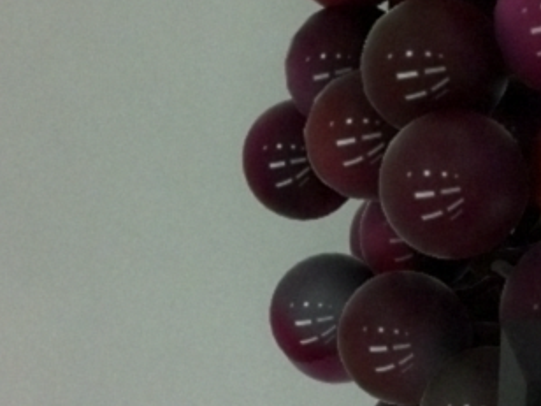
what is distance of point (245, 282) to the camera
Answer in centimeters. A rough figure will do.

34 cm

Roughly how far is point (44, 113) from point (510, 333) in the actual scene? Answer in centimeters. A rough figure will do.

23 cm

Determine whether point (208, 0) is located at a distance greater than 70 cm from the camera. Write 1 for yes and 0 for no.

0

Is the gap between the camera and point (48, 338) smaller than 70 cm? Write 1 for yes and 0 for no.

1

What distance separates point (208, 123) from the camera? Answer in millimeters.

332 mm

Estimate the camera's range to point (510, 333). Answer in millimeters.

169 mm

